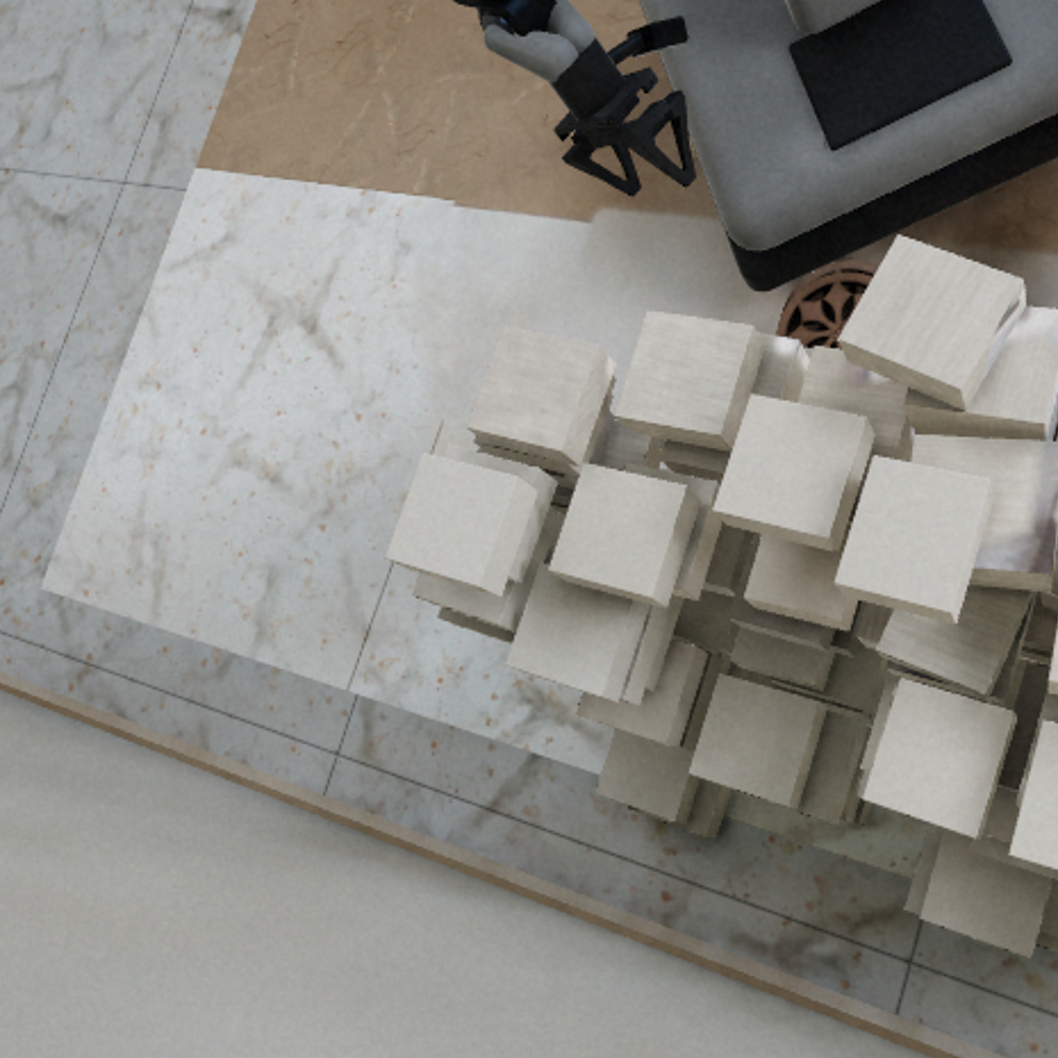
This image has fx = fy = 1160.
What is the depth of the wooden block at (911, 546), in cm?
82.4
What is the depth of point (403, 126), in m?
1.749
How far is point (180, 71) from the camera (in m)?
1.961
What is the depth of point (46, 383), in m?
1.913
